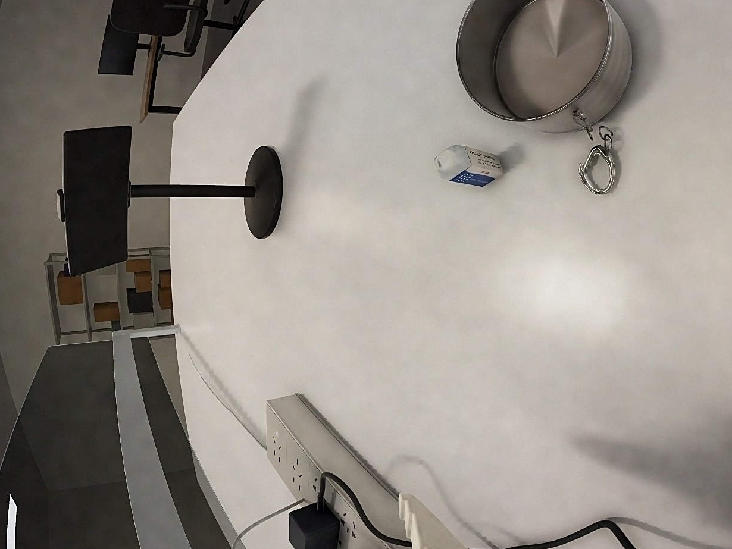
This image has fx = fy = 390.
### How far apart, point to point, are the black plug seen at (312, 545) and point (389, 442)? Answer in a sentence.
distance from the black plug seen at (312, 545) to point (389, 442) is roughly 10.9 cm

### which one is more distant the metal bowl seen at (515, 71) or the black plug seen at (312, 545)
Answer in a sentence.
Looking at the metal bowl seen at (515, 71) and the black plug seen at (312, 545), the one further back is the black plug.

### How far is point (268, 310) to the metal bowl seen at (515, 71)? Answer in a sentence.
The distance from point (268, 310) to the metal bowl seen at (515, 71) is 37.5 cm.

